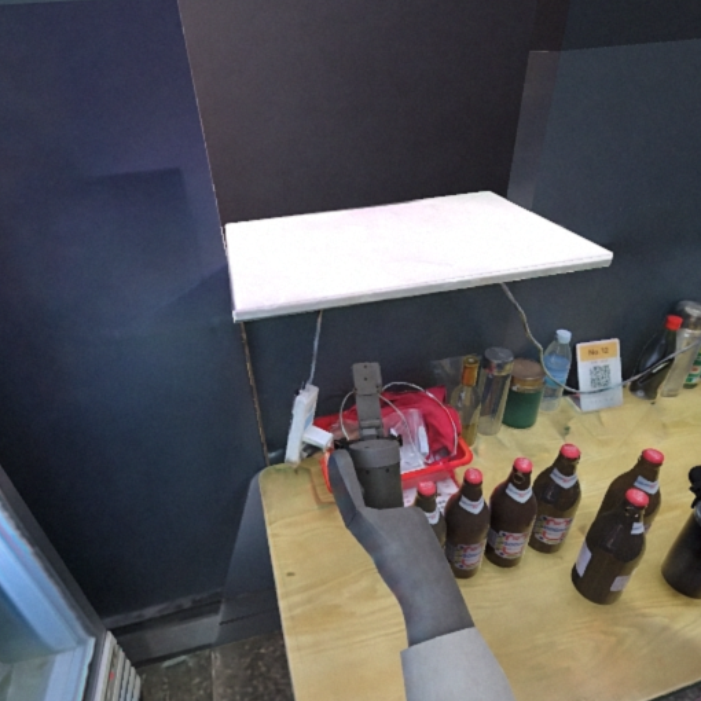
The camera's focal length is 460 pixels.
In terms of distance to the camera, between the brown beer bottle at (x=602, y=575) and the dark bottle at (x=652, y=378) the larger belongs to the dark bottle.
Checking the tumbler at (x=697, y=576) against the point at (x=424, y=564), the one with less depth is the point at (x=424, y=564).
The z-distance from the camera to the point at (x=568, y=422) is one hundred fourteen centimetres.
In this image, the depth of the point at (x=293, y=601) is roughly seventy-nine centimetres.
The point at (x=329, y=506) has a depth from the camera of ninety-five centimetres.
Straight-line distance, the brown beer bottle at (x=602, y=575) to the tumbler at (x=697, y=576): fifteen centimetres.
The point at (x=424, y=564) and the point at (x=568, y=422) are eighty-four centimetres apart.
Given the point at (x=615, y=395) and the point at (x=621, y=627), the farther one from the lens is the point at (x=615, y=395).
